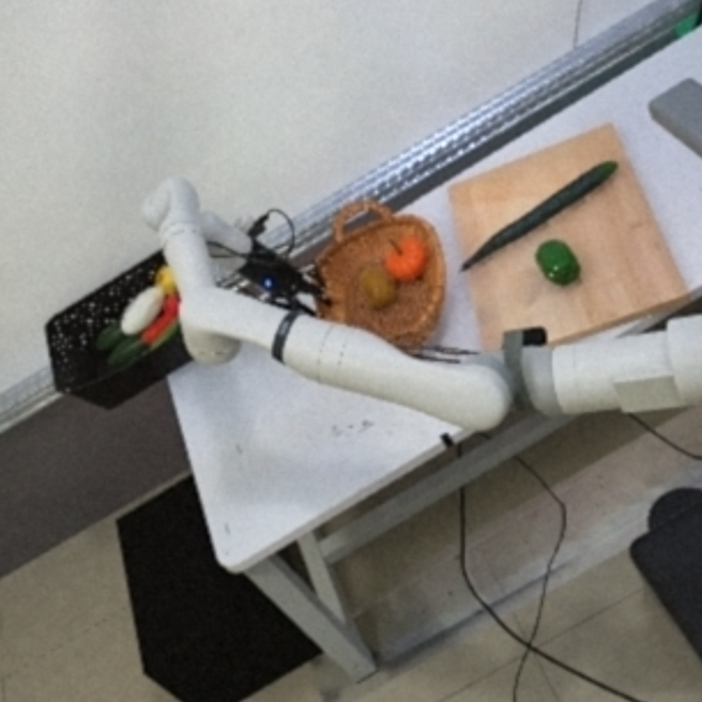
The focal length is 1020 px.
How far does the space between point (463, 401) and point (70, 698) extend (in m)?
1.54

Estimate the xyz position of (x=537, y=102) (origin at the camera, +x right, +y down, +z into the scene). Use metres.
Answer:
(0.424, -0.568, 2.294)

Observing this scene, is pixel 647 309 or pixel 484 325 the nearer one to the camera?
pixel 647 309

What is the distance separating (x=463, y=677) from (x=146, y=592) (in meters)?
0.69

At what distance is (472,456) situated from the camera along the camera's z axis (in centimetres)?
230.7

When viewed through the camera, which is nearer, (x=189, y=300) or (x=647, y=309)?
(x=189, y=300)

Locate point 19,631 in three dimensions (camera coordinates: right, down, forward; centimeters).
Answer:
(-85.6, 71.7, 267.9)

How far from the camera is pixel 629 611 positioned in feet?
6.68

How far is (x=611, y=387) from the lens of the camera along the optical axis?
134.8cm

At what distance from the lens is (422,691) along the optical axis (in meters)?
2.12

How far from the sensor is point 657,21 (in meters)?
2.25

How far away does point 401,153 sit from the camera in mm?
2343

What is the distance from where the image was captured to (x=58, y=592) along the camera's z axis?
2705 millimetres

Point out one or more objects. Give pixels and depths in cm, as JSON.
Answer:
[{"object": "dark green cucumber", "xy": [500, 238], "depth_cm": 192.8}]

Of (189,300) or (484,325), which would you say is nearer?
(189,300)

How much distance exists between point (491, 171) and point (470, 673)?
1008 mm

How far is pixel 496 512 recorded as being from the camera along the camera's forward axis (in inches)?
90.29

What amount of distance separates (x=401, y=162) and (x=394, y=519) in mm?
803
